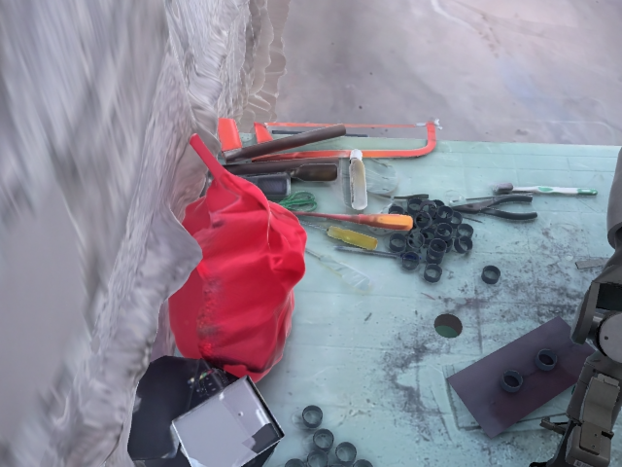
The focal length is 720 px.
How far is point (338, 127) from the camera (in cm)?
136.4
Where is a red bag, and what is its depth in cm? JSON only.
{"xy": [229, 313], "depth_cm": 96.2}
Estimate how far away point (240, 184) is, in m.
0.97
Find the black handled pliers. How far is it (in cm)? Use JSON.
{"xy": [494, 202], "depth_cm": 129.9}
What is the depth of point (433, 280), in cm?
119.6
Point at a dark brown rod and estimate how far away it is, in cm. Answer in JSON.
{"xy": [327, 134], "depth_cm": 135.9}
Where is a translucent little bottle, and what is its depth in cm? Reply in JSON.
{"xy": [361, 200], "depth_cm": 127.6}
